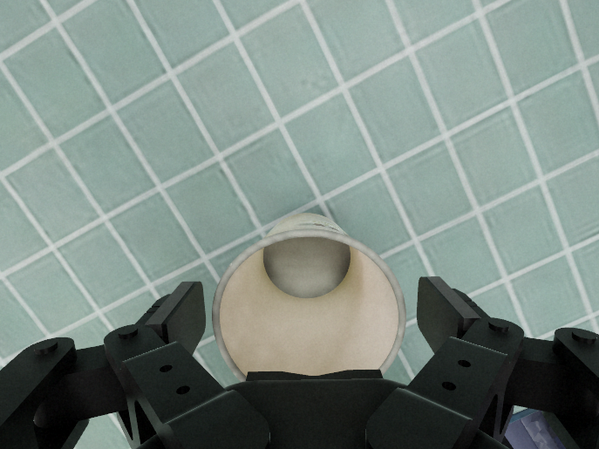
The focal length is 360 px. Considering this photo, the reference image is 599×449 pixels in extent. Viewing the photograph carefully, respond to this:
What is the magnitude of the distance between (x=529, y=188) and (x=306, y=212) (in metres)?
0.126

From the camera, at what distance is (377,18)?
0.183 meters

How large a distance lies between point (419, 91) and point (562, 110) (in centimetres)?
7.8

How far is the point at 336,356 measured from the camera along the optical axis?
159mm

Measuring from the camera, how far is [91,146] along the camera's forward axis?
19.9cm

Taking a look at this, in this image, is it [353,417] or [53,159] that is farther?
[53,159]

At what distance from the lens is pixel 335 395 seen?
0.073 m

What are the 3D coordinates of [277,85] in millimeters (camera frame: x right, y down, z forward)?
(-11, -73, 191)

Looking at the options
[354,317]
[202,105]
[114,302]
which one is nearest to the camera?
[354,317]

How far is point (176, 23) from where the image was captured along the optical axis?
18.5cm

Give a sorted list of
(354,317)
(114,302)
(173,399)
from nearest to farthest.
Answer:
(173,399) → (354,317) → (114,302)

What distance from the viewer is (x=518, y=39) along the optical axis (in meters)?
0.185

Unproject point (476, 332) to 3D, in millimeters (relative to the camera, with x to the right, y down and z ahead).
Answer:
(47, 29, 94)

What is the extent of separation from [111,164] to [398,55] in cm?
16.6

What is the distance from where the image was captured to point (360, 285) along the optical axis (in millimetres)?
182

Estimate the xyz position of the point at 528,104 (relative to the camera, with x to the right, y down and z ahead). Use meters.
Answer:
(0.122, -0.064, 0.191)

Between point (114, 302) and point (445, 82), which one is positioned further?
point (114, 302)

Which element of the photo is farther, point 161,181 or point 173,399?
point 161,181

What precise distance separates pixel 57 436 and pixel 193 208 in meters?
0.132

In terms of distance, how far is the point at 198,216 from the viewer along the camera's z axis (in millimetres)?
207

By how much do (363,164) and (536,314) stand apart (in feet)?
0.469

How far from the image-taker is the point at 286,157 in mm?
199

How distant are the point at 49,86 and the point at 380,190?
0.610 ft
